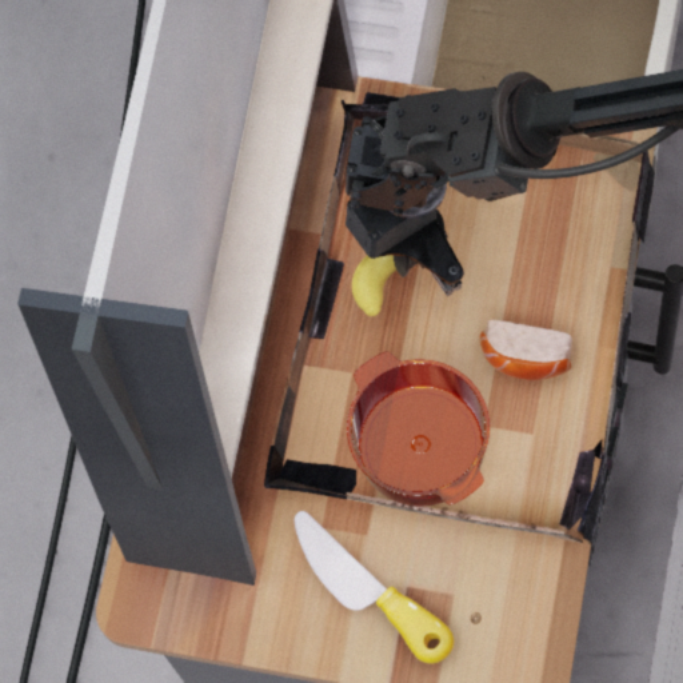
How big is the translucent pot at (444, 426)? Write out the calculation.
Physical span ≈ 8.9 cm
Edge pixels: (407, 505), (428, 360)
Span in the image = sqrt((428 - 407)^2 + (505 - 360)^2) = 147 px
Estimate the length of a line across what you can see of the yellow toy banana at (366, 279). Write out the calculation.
Physical span ≈ 2.0 cm
Edge pixels: (353, 275), (384, 286)
Span in the image = sqrt((384 - 353)^2 + (286 - 275)^2) = 33 px
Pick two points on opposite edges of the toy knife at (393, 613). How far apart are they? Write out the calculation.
Physical span ≈ 12.0 cm
Edge pixels: (297, 536), (446, 656)
Span in the image = sqrt((446 - 297)^2 + (656 - 536)^2) = 191 px
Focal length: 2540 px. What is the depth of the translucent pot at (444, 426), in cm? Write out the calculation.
Distance from the camera = focal length * physical span / span in the image = 2540 * 8.9 / 147 = 153.8 cm
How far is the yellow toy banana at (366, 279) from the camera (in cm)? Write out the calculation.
Distance from the camera = focal length * physical span / span in the image = 2540 * 2.0 / 33 = 153.9 cm
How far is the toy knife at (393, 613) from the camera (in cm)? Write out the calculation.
Distance from the camera = focal length * physical span / span in the image = 2540 * 12.0 / 191 = 159.6 cm
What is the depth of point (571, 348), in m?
1.568
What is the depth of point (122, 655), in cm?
208.0
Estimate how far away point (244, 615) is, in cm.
154.0
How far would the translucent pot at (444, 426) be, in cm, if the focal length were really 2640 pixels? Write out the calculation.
Distance from the camera = focal length * physical span / span in the image = 2640 * 8.9 / 147 = 159.8 cm
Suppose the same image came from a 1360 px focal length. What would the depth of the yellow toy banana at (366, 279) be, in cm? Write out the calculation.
Distance from the camera = focal length * physical span / span in the image = 1360 * 2.0 / 33 = 82.4 cm
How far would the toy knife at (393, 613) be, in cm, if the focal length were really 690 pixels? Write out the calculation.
Distance from the camera = focal length * physical span / span in the image = 690 * 12.0 / 191 = 43.4 cm
